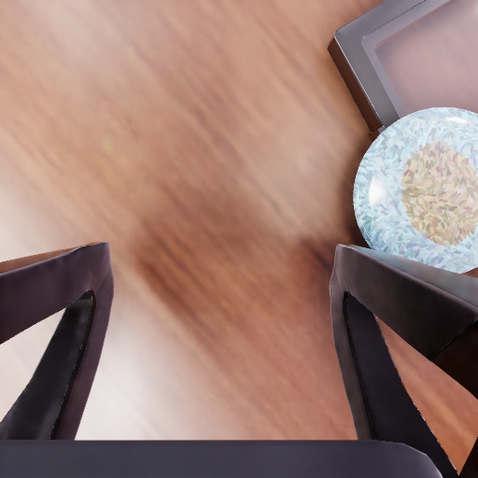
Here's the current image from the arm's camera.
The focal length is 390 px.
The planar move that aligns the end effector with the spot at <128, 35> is 2.6 cm to the left and 5.3 cm up.
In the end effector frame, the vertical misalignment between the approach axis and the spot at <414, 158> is 2.6 cm up.
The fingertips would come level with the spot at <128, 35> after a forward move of 3.6 cm.
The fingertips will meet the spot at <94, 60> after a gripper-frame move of 3.6 cm to the left, 4.7 cm up and 3.4 cm forward.
